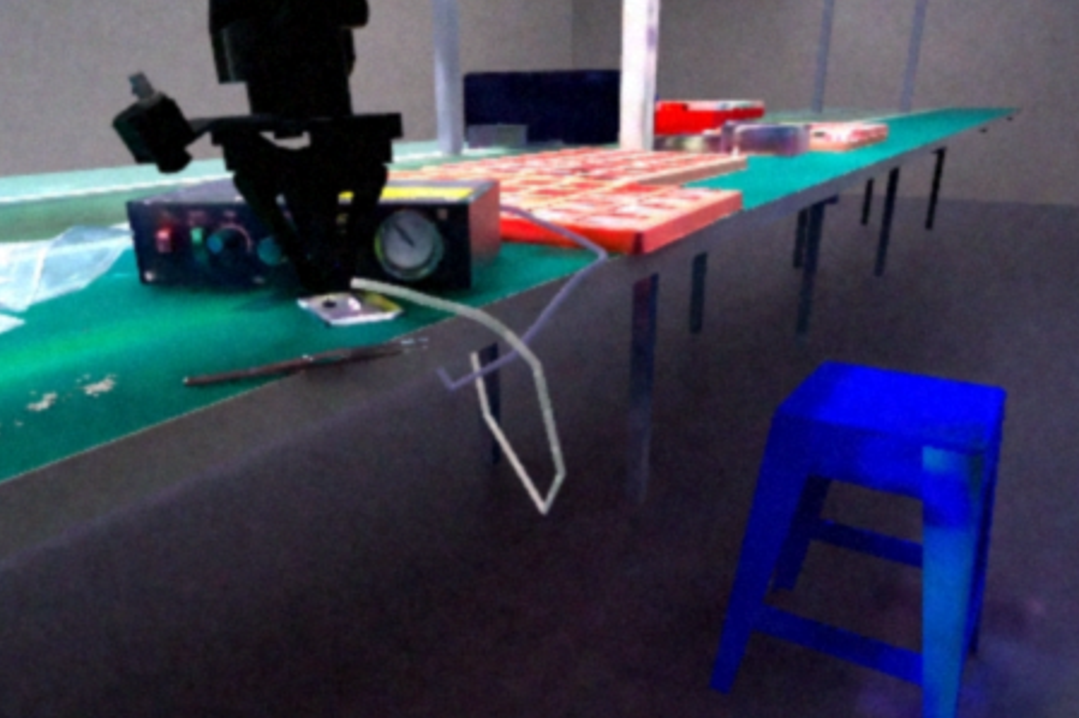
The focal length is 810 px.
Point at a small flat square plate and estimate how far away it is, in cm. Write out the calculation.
Position in the image: (335, 315)
Endpoints: (307, 313), (393, 303)
Size in the image = √((393 - 307)² + (313 - 303)²) = 87 px
Actual size ≈ 5.4 cm
Depth = focal length × actual size / size in the image = 810 × 5.4 / 87 = 50.3 cm
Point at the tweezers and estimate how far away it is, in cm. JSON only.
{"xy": [263, 371], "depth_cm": 39.3}
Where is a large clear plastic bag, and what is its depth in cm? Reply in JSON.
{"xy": [63, 270], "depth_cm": 49.0}
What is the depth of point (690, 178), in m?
1.213
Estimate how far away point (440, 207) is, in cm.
53.3
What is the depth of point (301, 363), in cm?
39.9
